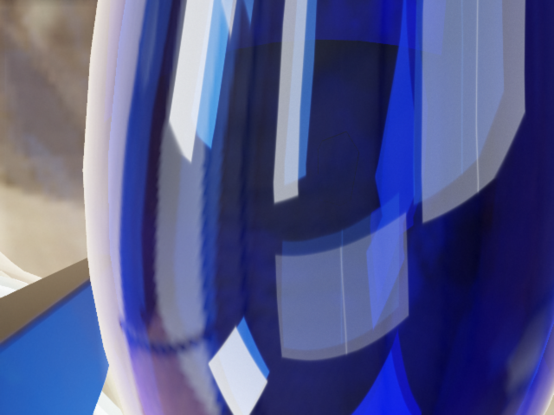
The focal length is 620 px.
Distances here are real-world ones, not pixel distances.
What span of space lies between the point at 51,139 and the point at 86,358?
4.6cm

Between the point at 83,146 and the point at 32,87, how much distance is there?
14 mm

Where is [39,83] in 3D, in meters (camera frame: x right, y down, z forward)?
(-0.042, -0.022, 0.109)

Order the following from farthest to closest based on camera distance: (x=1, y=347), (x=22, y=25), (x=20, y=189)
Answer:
(x=20, y=189) → (x=22, y=25) → (x=1, y=347)

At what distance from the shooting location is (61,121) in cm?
11.4

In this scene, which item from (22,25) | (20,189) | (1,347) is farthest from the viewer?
(20,189)

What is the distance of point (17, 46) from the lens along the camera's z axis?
0.105 meters

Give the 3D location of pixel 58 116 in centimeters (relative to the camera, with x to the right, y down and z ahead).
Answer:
(-4.0, -1.7, 11.3)

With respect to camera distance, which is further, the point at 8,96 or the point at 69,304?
the point at 8,96

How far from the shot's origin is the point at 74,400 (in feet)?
0.285

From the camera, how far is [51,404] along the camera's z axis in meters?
0.080

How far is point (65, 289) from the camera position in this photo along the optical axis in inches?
3.42

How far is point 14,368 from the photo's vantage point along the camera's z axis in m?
0.071

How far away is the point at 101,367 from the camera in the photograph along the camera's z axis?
9.7 centimetres

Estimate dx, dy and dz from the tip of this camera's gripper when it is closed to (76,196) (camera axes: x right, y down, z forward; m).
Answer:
(-0.049, -0.016, 0.016)

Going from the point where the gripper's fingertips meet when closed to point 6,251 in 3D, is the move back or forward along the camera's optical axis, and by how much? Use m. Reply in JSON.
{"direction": "forward", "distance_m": 0.030}

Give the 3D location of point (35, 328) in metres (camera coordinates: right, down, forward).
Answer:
(-0.029, 0.015, 0.075)

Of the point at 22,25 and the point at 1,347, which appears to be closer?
the point at 1,347

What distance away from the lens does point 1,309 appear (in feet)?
0.258

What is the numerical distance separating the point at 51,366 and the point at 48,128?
0.052m

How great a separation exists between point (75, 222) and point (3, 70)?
36 mm

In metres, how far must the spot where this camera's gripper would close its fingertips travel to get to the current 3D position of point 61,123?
0.056

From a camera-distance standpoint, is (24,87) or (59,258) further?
(59,258)

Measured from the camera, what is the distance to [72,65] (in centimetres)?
10.6
